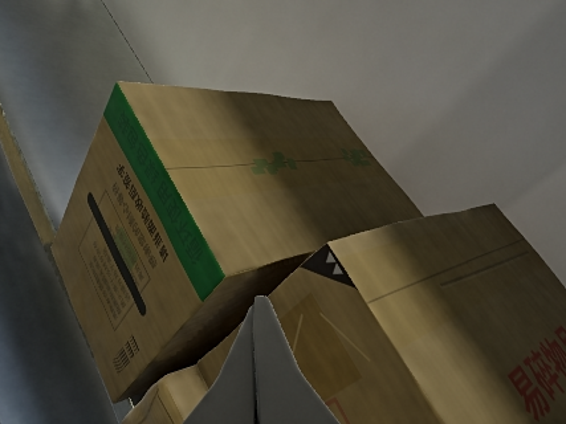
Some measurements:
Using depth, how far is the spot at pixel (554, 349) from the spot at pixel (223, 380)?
0.24 metres

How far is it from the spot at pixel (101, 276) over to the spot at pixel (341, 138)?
0.22 metres

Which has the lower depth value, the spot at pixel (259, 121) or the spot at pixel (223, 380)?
the spot at pixel (223, 380)

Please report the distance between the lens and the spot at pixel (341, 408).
0.21 metres

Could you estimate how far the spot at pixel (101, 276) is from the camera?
0.32 metres

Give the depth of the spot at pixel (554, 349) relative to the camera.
0.25 metres

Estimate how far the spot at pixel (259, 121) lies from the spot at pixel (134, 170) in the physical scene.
0.10 metres

